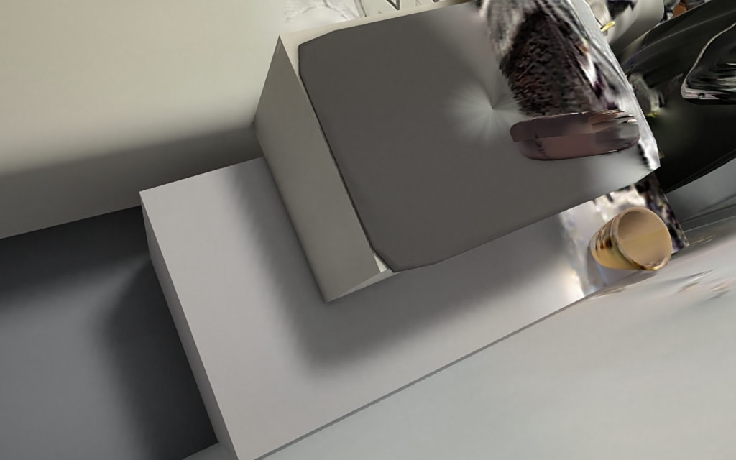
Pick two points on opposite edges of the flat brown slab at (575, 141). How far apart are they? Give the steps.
Real size ≈ 6.0 cm
Edge pixels: (572, 113), (577, 158)
Apparent size = √((577 - 572)² + (158 - 113)²) = 45 px
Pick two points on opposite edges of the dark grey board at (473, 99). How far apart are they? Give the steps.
Real size ≈ 29.9 cm
Edge pixels: (436, 8), (525, 226)
Apparent size = √((525 - 436)² + (226 - 8)²) = 235 px
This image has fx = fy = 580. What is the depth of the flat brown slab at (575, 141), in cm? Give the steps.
Distance from the camera = focal length · real size / apparent size = 580 · 6.0 / 45 = 77.3 cm
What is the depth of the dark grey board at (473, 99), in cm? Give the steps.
Distance from the camera = focal length · real size / apparent size = 580 · 29.9 / 235 = 73.8 cm
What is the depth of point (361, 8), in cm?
96.7
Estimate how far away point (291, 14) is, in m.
0.925
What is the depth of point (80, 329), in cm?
114.9
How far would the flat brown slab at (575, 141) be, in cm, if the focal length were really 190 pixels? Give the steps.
Distance from the camera = focal length · real size / apparent size = 190 · 6.0 / 45 = 25.3 cm
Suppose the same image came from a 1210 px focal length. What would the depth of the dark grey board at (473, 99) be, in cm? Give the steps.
Distance from the camera = focal length · real size / apparent size = 1210 · 29.9 / 235 = 154.0 cm
